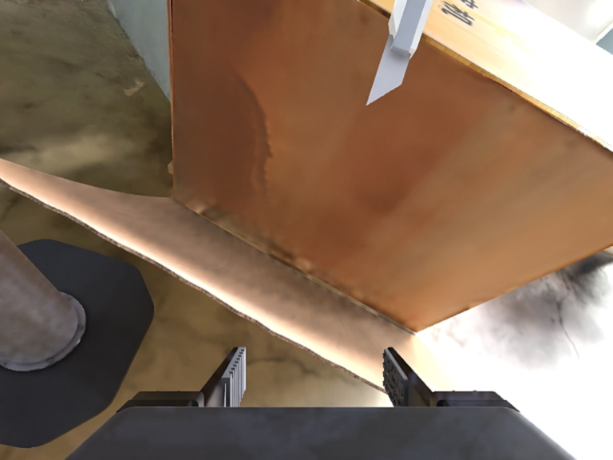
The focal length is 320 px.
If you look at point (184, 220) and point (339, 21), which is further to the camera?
point (184, 220)

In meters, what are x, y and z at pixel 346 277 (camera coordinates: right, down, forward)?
(0.146, 0.176, 1.180)

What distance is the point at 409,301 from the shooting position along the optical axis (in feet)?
3.73

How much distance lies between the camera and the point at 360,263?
42.64 inches

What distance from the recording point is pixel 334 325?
0.79 metres

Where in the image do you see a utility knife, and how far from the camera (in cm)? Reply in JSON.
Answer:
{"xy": [405, 39], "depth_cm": 15.9}

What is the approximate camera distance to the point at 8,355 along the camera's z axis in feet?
2.40

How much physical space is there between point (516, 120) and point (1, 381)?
1.30m

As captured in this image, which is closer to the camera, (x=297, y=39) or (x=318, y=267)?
(x=297, y=39)

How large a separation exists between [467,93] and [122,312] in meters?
1.05

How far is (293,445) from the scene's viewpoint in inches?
3.41

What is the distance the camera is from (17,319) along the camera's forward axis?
624mm

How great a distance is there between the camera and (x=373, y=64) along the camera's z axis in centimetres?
60.1

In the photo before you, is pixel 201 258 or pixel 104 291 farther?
pixel 104 291

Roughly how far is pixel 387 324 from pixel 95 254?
1.03 m

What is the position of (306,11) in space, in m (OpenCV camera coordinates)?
(0.001, -0.397, 0.580)

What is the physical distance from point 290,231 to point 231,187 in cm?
24.7

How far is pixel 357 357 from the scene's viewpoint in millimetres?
548
